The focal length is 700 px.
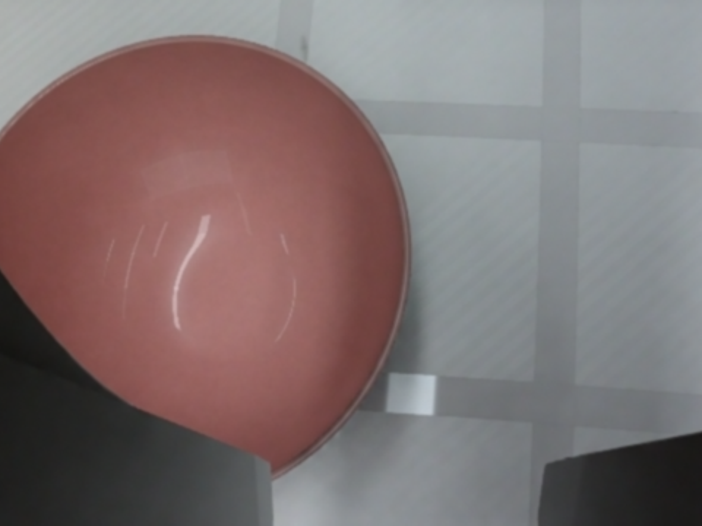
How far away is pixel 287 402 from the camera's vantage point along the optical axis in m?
0.201

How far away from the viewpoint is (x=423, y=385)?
212 millimetres

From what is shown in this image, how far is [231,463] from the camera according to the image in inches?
2.92

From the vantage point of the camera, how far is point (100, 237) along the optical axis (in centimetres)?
21.6

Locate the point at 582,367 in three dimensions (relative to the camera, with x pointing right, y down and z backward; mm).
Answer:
(68, 31, -207)

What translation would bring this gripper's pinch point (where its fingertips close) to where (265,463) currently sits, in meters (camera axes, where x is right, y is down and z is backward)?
(-0.021, -0.006, 0.009)

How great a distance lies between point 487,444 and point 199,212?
0.375ft

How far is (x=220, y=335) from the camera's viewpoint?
21.9 cm

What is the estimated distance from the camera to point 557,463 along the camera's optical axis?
99 millimetres

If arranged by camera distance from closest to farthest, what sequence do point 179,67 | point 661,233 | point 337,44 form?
1. point 179,67
2. point 661,233
3. point 337,44

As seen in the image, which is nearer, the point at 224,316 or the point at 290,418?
the point at 290,418

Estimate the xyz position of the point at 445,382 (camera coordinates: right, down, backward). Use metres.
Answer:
(0.028, 0.036, -0.211)

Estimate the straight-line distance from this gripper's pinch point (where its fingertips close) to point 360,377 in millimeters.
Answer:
69

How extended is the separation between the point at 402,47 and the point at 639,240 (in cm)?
9.9

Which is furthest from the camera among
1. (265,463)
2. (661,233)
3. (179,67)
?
(661,233)

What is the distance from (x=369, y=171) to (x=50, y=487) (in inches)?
6.10

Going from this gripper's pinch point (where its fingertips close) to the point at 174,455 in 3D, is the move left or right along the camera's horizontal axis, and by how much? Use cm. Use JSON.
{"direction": "left", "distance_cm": 2.2}

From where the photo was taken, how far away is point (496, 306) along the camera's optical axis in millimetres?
214

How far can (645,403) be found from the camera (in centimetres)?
20.3

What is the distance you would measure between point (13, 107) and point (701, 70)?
9.19 inches

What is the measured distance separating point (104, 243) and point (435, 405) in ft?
0.370

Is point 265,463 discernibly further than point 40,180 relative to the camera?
No

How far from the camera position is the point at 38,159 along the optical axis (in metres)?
0.192

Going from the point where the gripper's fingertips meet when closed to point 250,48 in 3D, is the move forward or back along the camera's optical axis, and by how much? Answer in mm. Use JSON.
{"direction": "forward", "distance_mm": 69}

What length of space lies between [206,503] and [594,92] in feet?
0.658

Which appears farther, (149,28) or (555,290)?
(149,28)

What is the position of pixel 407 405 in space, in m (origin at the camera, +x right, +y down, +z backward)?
(0.017, 0.043, -0.211)
